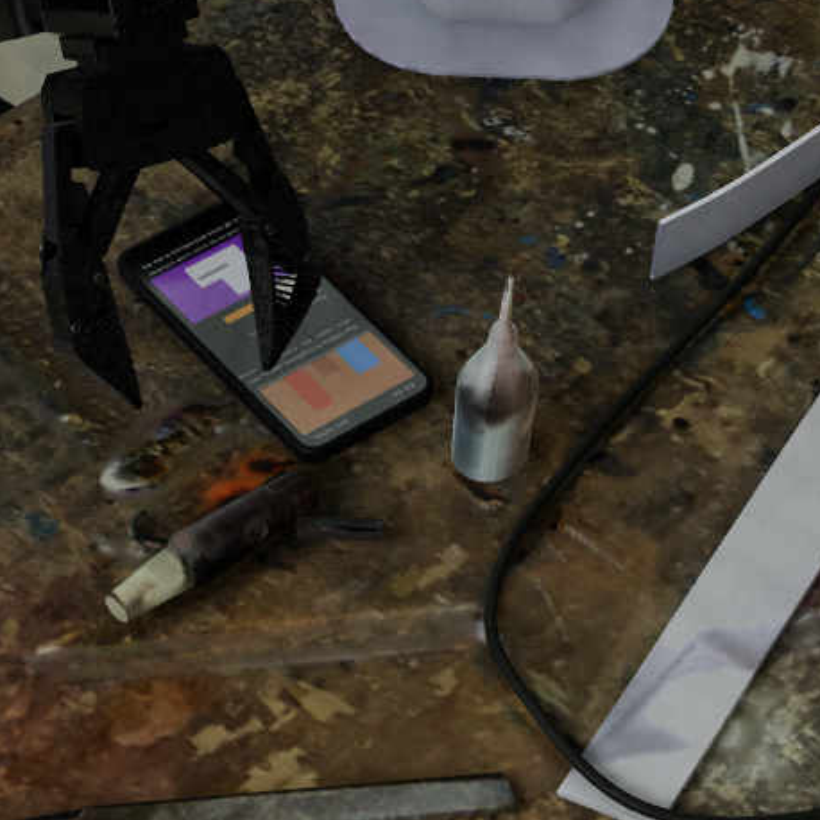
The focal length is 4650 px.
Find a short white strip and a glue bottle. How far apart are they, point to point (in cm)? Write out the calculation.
Short white strip: pixel (681, 666), depth ≈ 217.5 cm
Glue bottle: pixel (486, 387), depth ≈ 221.6 cm
Difference across the image ≈ 15.9 cm
Depth difference = 221.6 - 217.5 = 4.1 cm
Straight-line distance = √(difference across the image² + depth difference²) = √(15.9² + 4.1²) = 16.4 cm
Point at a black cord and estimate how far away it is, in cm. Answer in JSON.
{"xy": [512, 675], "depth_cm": 216.3}
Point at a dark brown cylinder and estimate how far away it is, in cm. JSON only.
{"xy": [206, 546], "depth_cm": 219.3}
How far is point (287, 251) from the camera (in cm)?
220.3
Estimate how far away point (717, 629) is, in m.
2.191
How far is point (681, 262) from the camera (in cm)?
235.7
